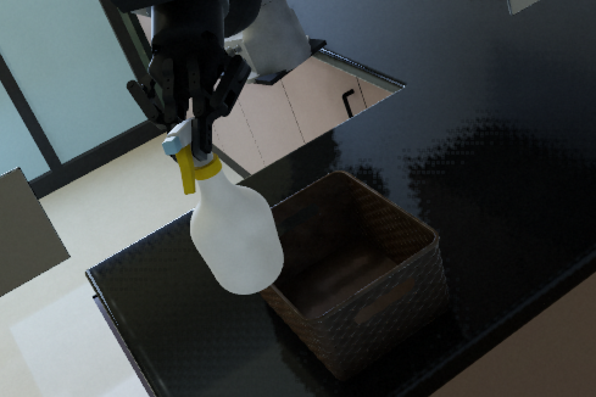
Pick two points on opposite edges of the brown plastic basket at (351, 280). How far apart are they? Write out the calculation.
Physical span ≈ 20.3 cm
Opposite edges: (279, 315), (417, 218)
Apparent span = √((417 - 279)² + (315 - 218)²) = 169 px
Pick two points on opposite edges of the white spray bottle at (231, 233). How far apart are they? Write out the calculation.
Physical span ≈ 8.4 cm
Opposite edges: (197, 249), (273, 215)
Apparent span = √((273 - 197)² + (249 - 215)²) = 83 px
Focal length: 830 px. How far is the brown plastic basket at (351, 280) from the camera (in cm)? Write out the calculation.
Distance = focal length · physical span / apparent span = 830 · 20.3 / 169 = 99.7 cm
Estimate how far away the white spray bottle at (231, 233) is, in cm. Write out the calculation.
Distance = focal length · physical span / apparent span = 830 · 8.4 / 83 = 84.0 cm
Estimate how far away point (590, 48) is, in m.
1.397
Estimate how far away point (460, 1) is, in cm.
173.4
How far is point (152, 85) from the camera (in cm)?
85.4
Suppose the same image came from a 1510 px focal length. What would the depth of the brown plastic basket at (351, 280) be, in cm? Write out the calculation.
Distance = focal length · physical span / apparent span = 1510 · 20.3 / 169 = 181.4 cm
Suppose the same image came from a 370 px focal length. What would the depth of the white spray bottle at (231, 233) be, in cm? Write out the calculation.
Distance = focal length · physical span / apparent span = 370 · 8.4 / 83 = 37.4 cm
